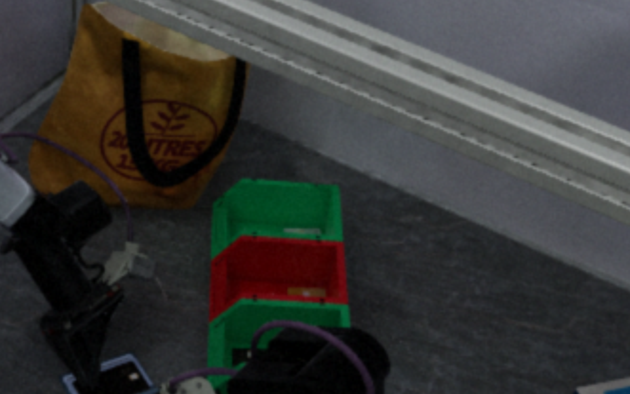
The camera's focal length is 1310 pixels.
Give me the depth of the spot at pixel (x=130, y=372).
Answer:
Approximately 1.67 meters
Give me the depth of the green bin at pixel (x=236, y=214).
Answer:
Approximately 1.92 meters
Give me the depth of the black card at pixel (x=128, y=381).
Answer:
Approximately 1.66 meters
Give me the depth of the spot at pixel (x=598, y=157).
Answer:
Approximately 0.59 meters
